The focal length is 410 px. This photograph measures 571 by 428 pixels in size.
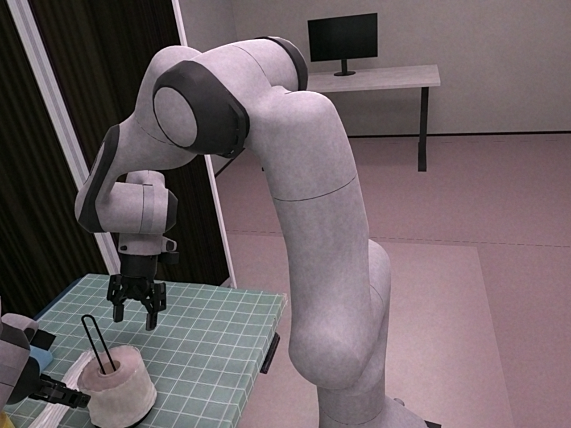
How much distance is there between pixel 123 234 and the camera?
85.9cm

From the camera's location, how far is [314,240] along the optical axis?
48.4 cm

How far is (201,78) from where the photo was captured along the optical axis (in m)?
0.427

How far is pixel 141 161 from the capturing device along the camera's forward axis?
0.625m

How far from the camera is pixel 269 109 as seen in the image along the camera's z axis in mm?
455

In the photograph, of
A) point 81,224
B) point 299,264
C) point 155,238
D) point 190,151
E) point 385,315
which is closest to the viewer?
point 190,151

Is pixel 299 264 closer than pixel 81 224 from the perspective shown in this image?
Yes

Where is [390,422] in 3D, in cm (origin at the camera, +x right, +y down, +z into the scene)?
(16.8, 33.6, 66.2)

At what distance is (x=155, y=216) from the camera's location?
0.775 m

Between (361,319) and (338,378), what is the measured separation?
0.239 feet

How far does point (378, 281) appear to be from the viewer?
1.881 ft

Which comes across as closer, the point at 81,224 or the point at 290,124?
the point at 290,124

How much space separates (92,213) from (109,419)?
0.421 metres

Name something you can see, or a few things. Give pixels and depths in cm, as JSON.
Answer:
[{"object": "black toilet paper holder", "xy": [97, 327], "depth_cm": 80.9}]

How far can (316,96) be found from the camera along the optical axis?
0.454 m

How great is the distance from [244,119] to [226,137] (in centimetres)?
2.8

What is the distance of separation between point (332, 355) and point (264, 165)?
0.233 metres

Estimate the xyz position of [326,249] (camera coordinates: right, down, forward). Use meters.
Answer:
(0.048, 0.042, 0.486)
